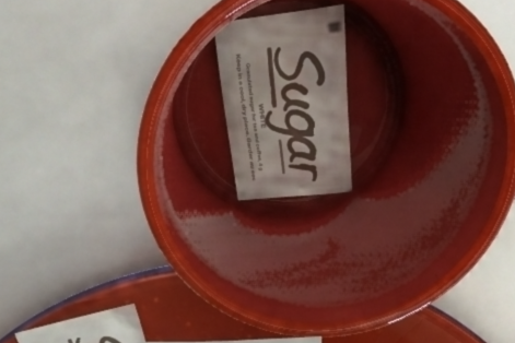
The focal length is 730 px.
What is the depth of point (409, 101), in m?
0.239
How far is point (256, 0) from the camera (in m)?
0.161
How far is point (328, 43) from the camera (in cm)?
23.4
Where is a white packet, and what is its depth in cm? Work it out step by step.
Pixel: (258, 84)
Endpoints: (279, 14), (293, 196)
Size in pixels = √((293 - 279)² + (196 - 14)²) = 183 px
Real size ≈ 6.2 cm
Distance = focal length · real size / size in pixels = 730 · 6.2 / 183 = 24.7 cm
